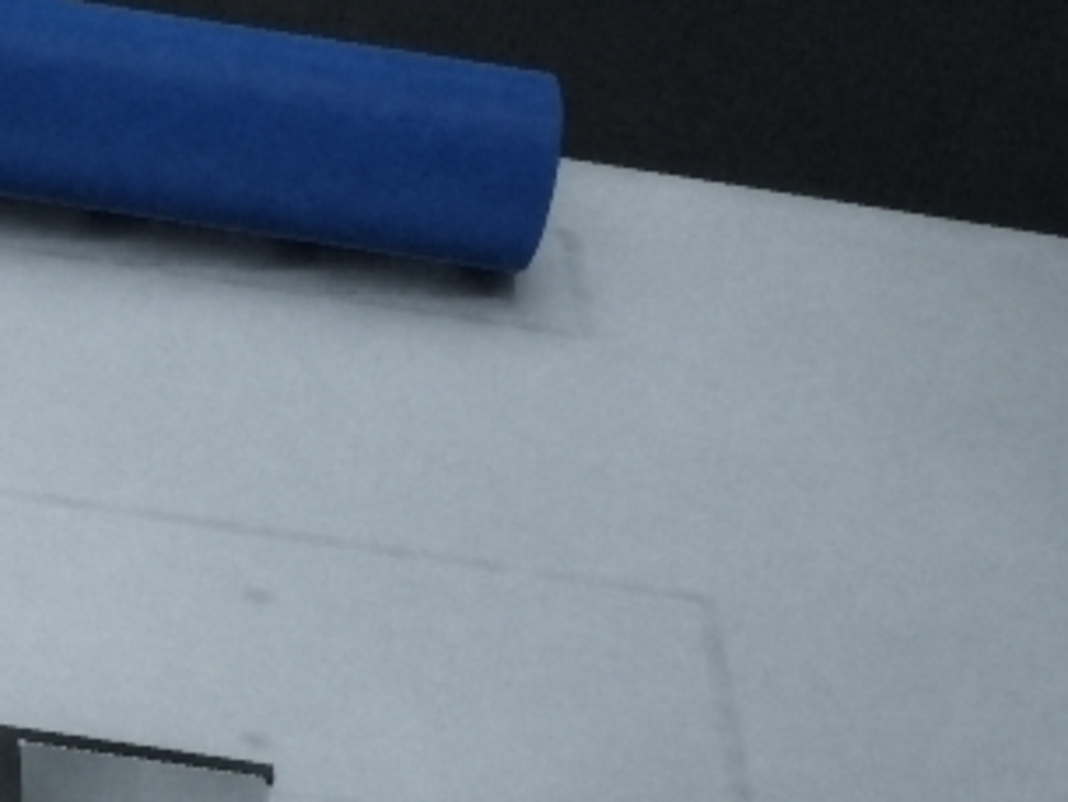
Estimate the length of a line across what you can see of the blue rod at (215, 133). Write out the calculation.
Physical span ≈ 1.5 cm
Endpoints: (202, 224), (231, 24)
Span in the image = sqrt((231 - 202)^2 + (224 - 24)^2) = 202 px
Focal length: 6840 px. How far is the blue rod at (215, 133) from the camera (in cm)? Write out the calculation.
Depth = focal length * physical span / span in the image = 6840 * 1.5 / 202 = 50.8 cm
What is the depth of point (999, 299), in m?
0.523
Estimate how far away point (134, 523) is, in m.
0.474
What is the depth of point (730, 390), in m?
0.504
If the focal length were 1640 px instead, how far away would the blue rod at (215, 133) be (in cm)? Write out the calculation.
Depth = focal length * physical span / span in the image = 1640 * 1.5 / 202 = 12.2 cm
